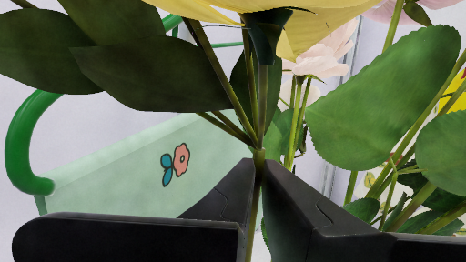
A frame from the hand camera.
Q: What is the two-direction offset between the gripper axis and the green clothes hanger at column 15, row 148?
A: 104 mm left, 4 mm up
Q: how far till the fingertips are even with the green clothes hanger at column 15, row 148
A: roughly 10 mm
